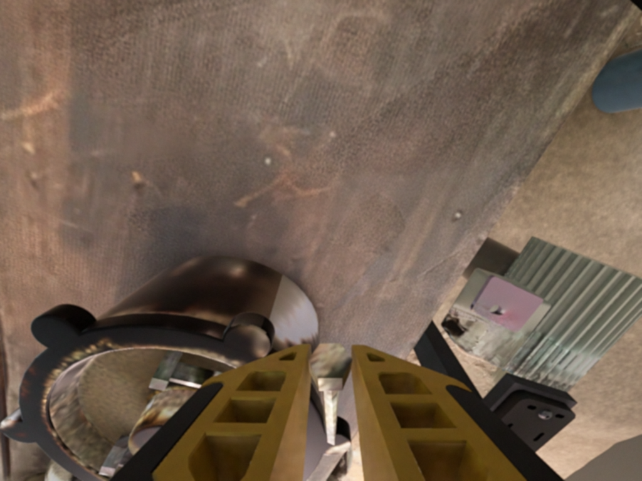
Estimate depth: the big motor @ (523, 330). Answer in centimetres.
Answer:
55.7 centimetres
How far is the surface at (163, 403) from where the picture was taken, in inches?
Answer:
5.8 inches
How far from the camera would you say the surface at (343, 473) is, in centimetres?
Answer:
125.0 centimetres
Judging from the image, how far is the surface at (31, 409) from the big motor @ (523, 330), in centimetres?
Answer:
77.3 centimetres
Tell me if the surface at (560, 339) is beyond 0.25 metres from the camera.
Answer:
Yep
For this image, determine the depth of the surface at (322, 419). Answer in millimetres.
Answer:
145 millimetres
